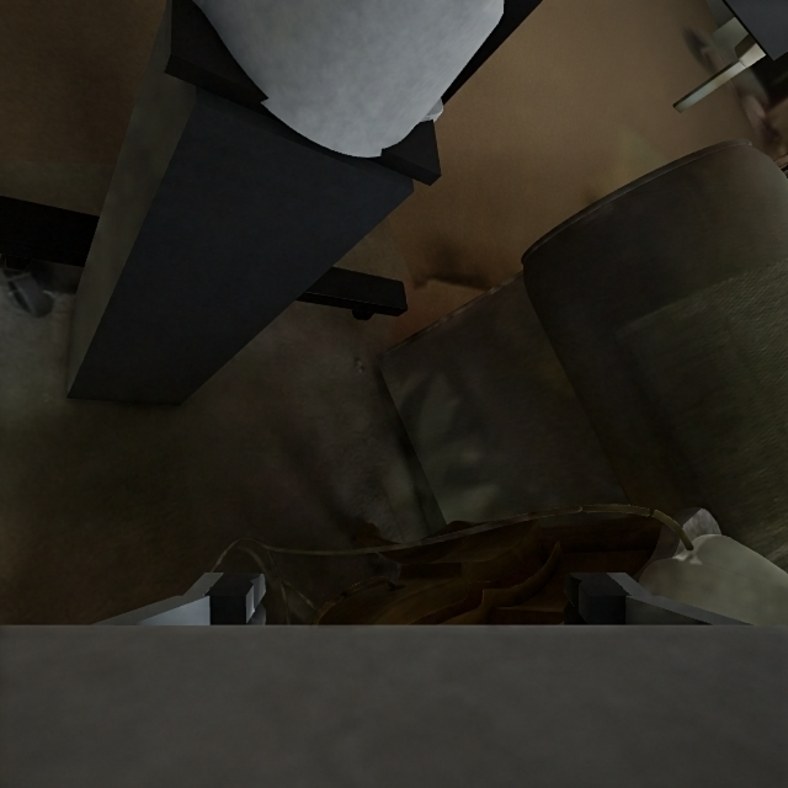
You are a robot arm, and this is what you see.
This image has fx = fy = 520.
Identify whether the point at (271, 62) is left or right of the gripper in the image.
Left, I think.

Identify whether the point at (724, 452) is left or right of the gripper in the image.
Right, I think.

Identify whether the point at (198, 58) is left or right of the gripper in the image.
Left, I think.

Given the gripper's current pointing direction, how far ahead of the fingertips is the point at (724, 452)? A rough figure will do.
Looks like 0.32m.

What advance is still needed to bring the fingertips level with the point at (198, 58)? A rough figure will do.
0.12m more.

